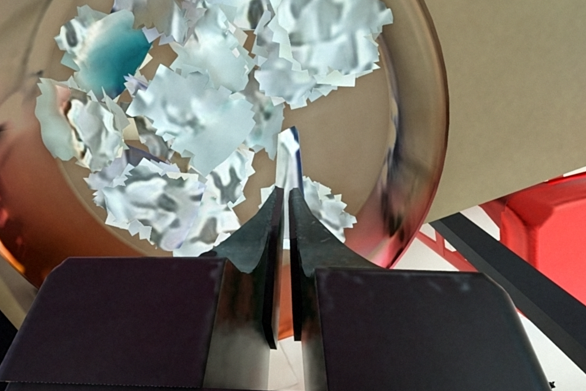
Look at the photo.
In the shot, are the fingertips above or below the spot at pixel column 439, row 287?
Above
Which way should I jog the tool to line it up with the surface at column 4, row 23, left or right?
left
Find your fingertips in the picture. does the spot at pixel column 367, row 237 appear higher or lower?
Lower
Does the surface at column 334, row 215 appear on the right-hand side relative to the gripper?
Yes
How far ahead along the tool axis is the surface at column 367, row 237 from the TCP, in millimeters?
17
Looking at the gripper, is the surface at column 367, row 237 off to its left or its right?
right
